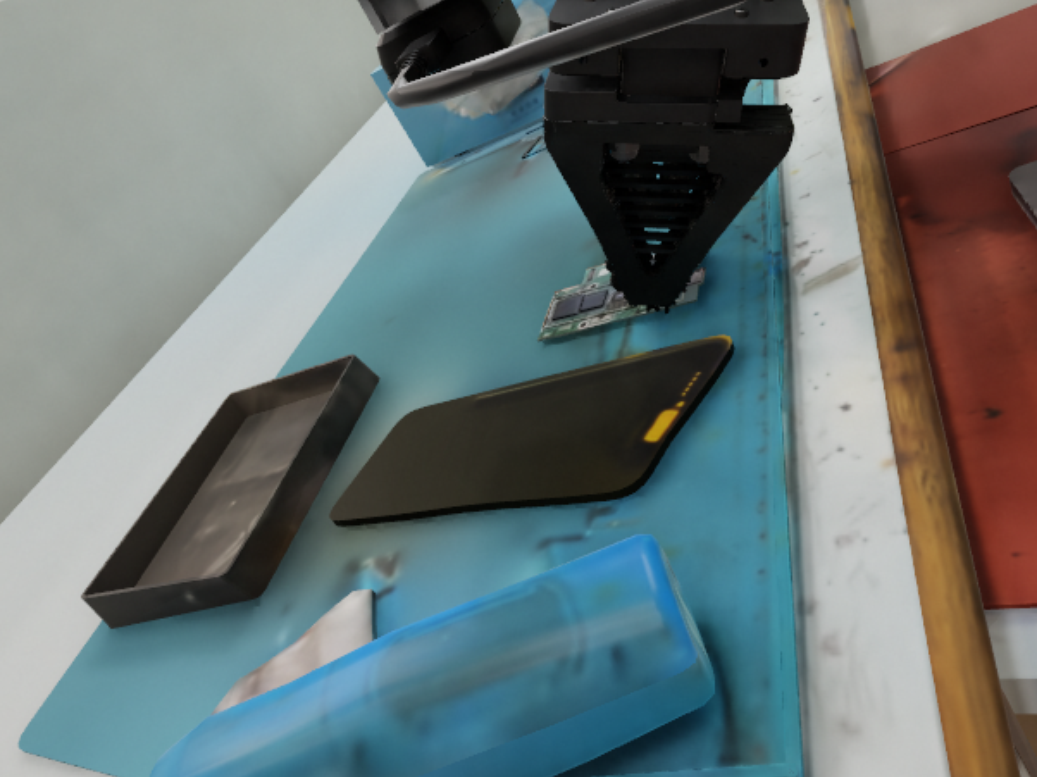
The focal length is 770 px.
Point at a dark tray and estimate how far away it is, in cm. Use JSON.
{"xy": [271, 441], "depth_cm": 36.0}
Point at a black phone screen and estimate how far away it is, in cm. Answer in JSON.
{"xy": [431, 448], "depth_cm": 28.5}
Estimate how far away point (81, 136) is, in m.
0.563
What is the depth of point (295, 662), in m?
0.229
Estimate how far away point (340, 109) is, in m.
0.836
